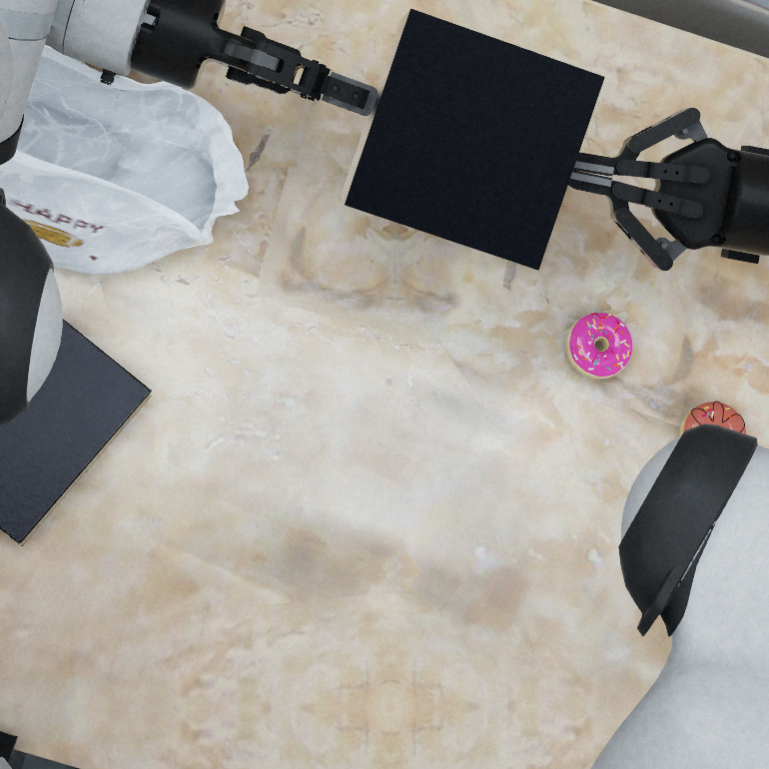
What does the pink mini donut at [607, 365] measure across? Reply in plain English. 0.06 m, roughly.
Pick the farther one: the pink mini donut at [607, 365] or the black box at [479, 152]. Reply in plain English. The pink mini donut is more distant.
